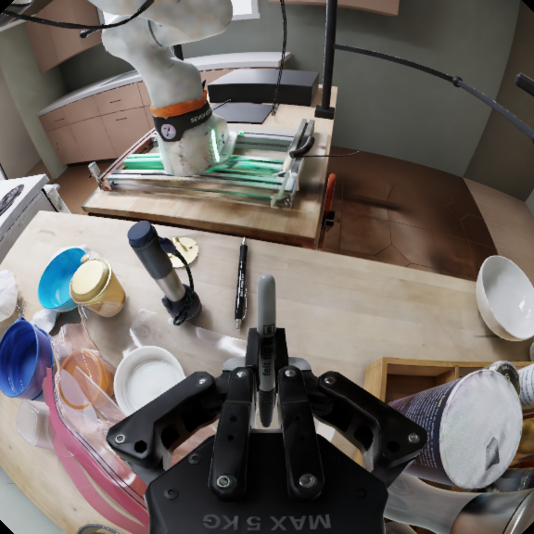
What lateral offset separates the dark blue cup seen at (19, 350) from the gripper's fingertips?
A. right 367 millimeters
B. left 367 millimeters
B. left 367 millimeters
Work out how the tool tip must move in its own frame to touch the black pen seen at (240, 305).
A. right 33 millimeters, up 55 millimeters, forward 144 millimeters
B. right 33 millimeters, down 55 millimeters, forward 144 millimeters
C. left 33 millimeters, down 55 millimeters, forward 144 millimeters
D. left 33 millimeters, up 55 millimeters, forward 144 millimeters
C. left 33 millimeters, down 55 millimeters, forward 144 millimeters
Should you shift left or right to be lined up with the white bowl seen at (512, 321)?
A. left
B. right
B. right
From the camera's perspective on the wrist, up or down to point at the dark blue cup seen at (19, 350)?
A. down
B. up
A. down
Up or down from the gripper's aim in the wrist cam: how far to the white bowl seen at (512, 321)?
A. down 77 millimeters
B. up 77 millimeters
A. down 77 millimeters
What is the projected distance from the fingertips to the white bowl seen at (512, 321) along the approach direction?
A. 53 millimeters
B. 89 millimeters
B. 89 millimeters
